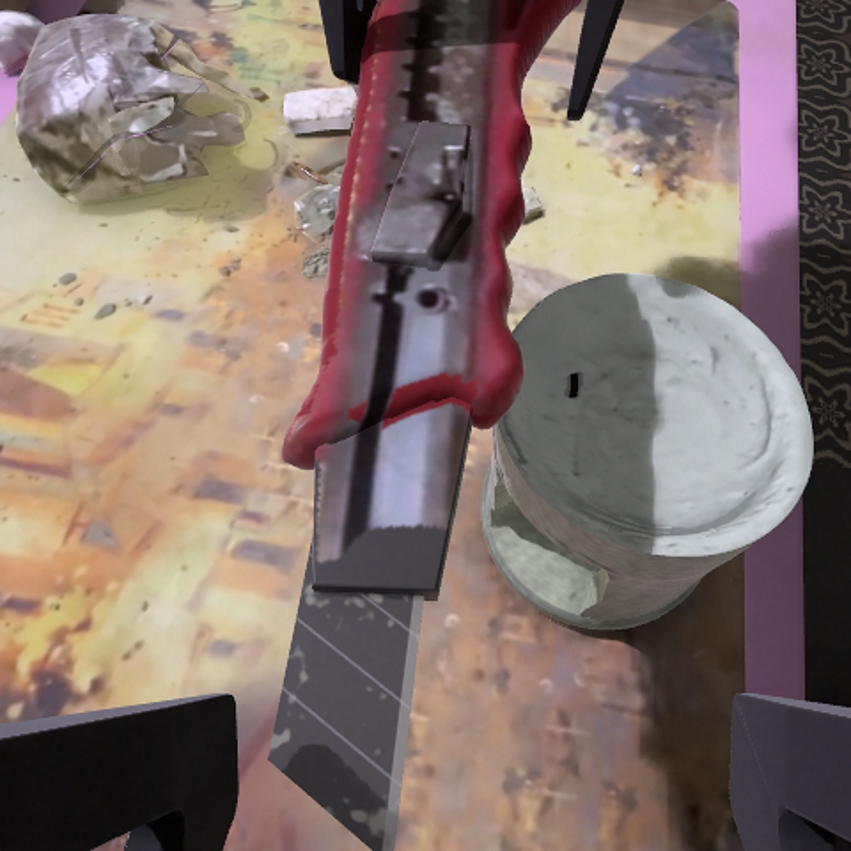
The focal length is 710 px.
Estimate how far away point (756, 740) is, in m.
0.078
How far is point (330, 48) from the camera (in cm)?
15.3
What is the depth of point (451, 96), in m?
0.149
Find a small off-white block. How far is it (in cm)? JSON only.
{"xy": [323, 116], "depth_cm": 32.0}
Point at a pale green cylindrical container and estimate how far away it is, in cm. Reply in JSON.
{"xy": [656, 483], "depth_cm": 17.7}
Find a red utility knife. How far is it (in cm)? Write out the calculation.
Position in the image: (387, 536)
Opposite edges: (310, 391), (490, 428)
Span in pixels = √((490 − 310)² + (428 − 391)²) = 184 px
True span ≈ 3.0 cm
Distance from the camera = focal length × true span ÷ span in pixels = 710 × 3.0 ÷ 184 = 11.6 cm
